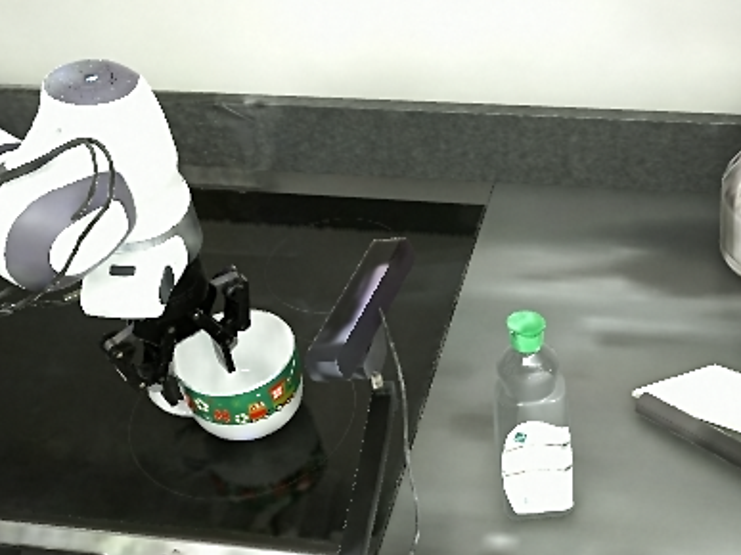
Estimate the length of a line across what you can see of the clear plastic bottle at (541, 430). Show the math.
Actual size: about 6.8 cm
Opposite edges: (494, 433), (570, 429)
Size in pixels = sqrt((570 - 494)^2 + (433 - 429)^2) = 76 px
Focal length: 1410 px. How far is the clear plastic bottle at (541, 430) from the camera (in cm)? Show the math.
Distance = focal length * actual size / size in pixels = 1410 * 6.8 / 76 = 126.2 cm
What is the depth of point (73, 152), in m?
1.04
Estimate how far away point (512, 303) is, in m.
1.55
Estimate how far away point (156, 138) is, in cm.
108.5
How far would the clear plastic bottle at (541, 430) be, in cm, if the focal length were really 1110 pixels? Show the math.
Distance = focal length * actual size / size in pixels = 1110 * 6.8 / 76 = 99.3 cm
